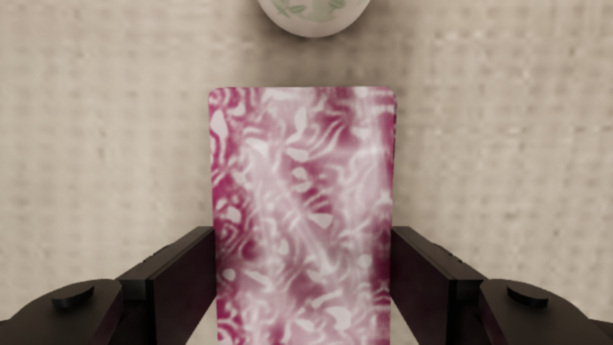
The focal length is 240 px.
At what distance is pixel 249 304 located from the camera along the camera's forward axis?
0.078 metres

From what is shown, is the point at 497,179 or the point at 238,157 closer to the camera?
the point at 238,157

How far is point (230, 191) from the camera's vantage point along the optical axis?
75 mm

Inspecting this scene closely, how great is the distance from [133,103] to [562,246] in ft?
0.659

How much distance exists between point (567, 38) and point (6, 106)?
23.7 centimetres

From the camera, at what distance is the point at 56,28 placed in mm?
98

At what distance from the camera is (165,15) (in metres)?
0.098

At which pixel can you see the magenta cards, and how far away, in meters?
[337, 219], 0.076 meters

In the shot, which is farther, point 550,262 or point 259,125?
point 550,262

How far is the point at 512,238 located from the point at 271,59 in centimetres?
13.3

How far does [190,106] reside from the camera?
102 millimetres

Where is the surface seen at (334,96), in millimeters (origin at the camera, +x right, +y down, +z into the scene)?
(9, -23, 73)

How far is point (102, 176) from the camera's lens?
105 mm

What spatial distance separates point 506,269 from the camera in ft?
0.364

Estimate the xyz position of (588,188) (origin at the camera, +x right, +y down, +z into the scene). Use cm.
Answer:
(12.6, 0.7, 10.7)

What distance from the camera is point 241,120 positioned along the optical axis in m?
0.074

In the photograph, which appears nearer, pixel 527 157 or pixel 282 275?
pixel 282 275

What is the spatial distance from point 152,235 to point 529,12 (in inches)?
7.33
